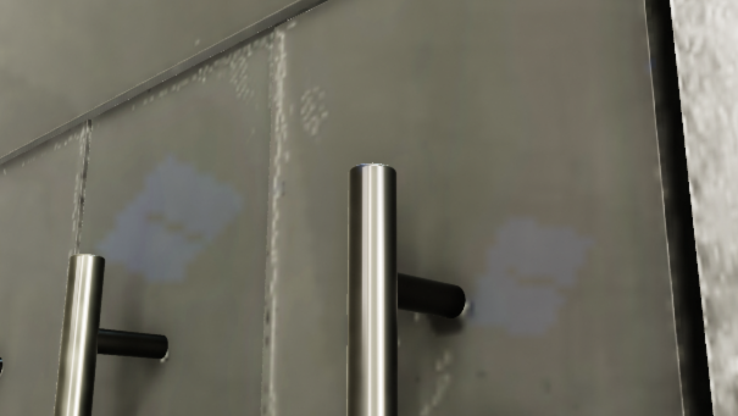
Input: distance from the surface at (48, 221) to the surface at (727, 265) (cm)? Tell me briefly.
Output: It's about 33.1 centimetres.
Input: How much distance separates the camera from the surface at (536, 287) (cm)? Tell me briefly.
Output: Roughly 20.4 centimetres.
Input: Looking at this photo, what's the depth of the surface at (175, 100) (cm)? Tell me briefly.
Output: Looks like 34.6 centimetres.
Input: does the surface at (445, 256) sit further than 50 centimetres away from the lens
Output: no
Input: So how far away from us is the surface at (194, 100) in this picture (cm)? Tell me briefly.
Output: Somewhere near 33.5 centimetres.
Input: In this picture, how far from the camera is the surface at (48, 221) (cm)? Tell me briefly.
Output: Estimated at 40.6 centimetres.
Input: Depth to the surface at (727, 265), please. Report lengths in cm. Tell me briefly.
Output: About 15.7 centimetres.
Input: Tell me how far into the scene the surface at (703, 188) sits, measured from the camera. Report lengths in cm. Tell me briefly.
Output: 16.4 centimetres, roughly.
